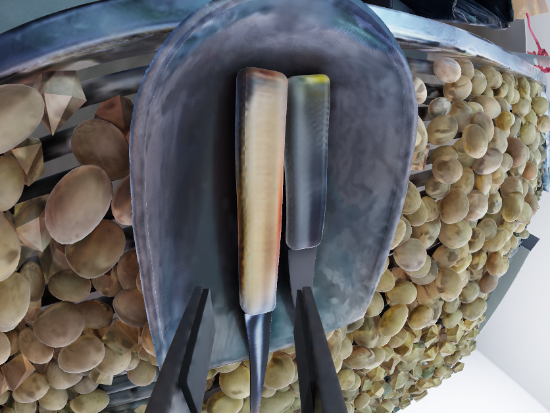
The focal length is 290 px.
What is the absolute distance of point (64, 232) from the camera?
0.121 meters

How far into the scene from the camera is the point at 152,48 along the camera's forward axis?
174 millimetres

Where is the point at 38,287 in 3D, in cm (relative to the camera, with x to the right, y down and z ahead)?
(-18.8, 6.1, 16.7)

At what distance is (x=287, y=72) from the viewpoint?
18.0 cm

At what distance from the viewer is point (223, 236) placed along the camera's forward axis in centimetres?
19.3

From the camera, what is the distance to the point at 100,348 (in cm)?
17.6

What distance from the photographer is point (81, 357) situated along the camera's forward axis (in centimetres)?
16.4

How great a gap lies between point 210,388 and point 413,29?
479 mm

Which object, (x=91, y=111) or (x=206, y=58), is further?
(x=91, y=111)

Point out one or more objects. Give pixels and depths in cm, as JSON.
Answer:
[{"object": "brownish potato", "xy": [456, 203], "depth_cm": 29.0}, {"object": "white pole", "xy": [531, 58], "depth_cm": 34.3}, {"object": "tan handled knife", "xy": [270, 124], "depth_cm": 16.6}]

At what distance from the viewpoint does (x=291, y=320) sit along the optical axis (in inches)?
8.68

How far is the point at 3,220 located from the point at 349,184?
242mm

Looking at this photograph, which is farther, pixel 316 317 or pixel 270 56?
pixel 270 56

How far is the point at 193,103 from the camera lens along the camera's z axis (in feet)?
0.509

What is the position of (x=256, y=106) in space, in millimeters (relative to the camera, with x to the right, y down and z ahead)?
(-10, -58, 160)

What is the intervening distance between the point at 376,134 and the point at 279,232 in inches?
3.89

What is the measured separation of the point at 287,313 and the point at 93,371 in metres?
0.203

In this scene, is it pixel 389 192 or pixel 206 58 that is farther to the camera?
pixel 389 192
